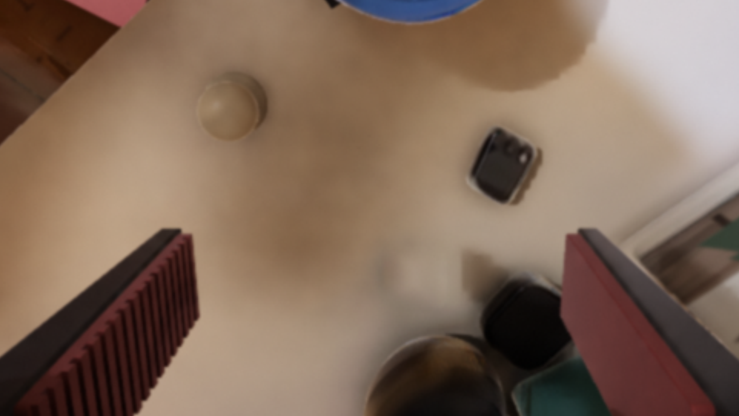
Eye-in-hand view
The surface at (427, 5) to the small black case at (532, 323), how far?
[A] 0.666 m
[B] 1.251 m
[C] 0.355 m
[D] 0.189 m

D

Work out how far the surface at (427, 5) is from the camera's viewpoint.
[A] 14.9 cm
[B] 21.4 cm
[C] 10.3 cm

B

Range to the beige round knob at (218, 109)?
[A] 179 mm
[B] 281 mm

B

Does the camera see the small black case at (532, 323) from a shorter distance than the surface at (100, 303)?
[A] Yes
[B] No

B

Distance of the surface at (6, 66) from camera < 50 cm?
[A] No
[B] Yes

A

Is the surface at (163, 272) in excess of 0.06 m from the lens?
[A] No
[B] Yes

B

